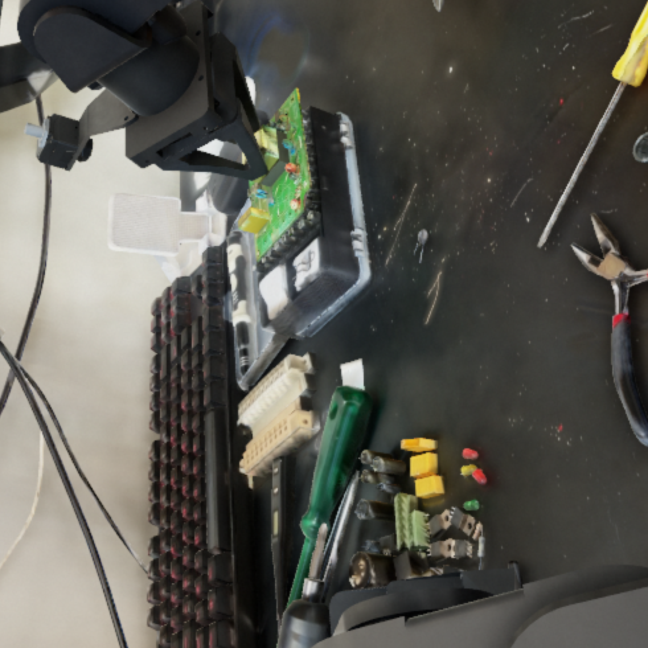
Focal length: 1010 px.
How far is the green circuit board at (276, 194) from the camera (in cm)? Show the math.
Real size ≈ 12.0 cm
Edges: (265, 255), (296, 87)
Apparent size = sqrt((296 - 265)^2 + (255 - 87)^2) = 171 px
Distance from the camera = focal length * real size / apparent size = 1010 * 12.0 / 171 = 70.9 cm
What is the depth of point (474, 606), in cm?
21.1
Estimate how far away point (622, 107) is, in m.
0.527
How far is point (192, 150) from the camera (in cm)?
63.3
